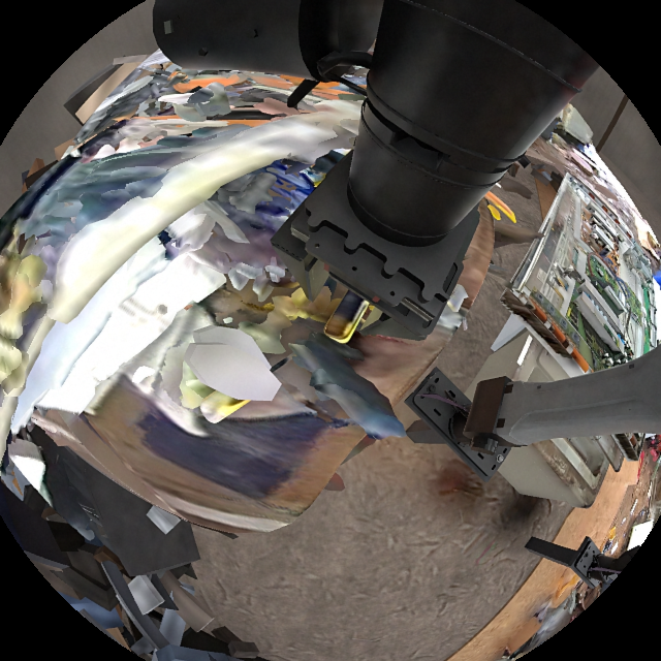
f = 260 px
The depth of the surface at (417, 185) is 71 mm.
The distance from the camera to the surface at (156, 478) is 168 mm.
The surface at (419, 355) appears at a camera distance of 218 mm.
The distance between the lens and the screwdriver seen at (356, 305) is 212 mm.
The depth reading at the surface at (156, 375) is 207 mm.
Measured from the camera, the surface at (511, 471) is 493 mm away.
